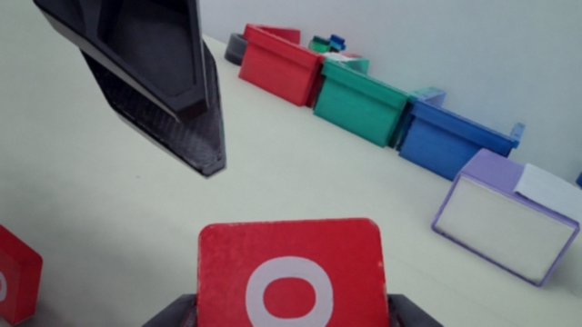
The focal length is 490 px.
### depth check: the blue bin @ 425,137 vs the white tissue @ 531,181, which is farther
blue bin

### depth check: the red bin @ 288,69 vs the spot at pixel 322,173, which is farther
red bin @ 288,69

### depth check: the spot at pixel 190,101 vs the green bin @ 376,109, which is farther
green bin @ 376,109

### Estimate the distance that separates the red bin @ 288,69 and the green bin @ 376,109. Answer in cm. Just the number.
12.9

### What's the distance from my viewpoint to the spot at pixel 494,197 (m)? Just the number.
0.391

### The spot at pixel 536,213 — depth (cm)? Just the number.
37.8

